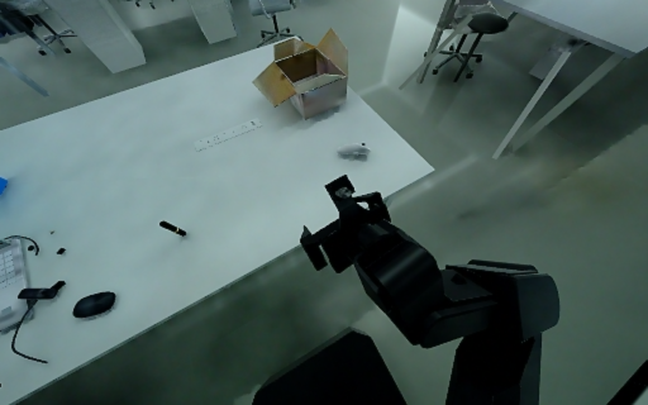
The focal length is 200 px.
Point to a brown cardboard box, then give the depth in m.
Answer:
[313,67], 1.008 m

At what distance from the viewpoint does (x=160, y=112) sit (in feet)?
3.136

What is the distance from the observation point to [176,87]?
104.0 cm

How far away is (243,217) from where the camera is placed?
68.3 cm

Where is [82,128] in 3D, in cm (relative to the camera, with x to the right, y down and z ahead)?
(-112.1, -34.4, 92.4)

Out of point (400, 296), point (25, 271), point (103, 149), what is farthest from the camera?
point (103, 149)

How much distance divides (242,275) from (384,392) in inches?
31.33

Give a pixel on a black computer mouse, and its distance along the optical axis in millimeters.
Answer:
[91,306], 548 millimeters

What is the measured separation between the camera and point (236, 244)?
63.9 cm

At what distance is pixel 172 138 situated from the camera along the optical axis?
0.870 metres

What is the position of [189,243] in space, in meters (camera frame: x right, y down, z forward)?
(-0.439, 0.134, 0.647)

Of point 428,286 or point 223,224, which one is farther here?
point 223,224

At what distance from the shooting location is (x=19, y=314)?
1.827 feet

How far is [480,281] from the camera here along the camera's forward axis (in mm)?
295

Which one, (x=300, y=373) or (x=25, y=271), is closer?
(x=25, y=271)

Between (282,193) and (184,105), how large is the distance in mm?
735

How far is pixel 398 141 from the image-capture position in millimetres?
813

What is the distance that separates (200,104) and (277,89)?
1.429 ft

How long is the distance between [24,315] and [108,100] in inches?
39.29
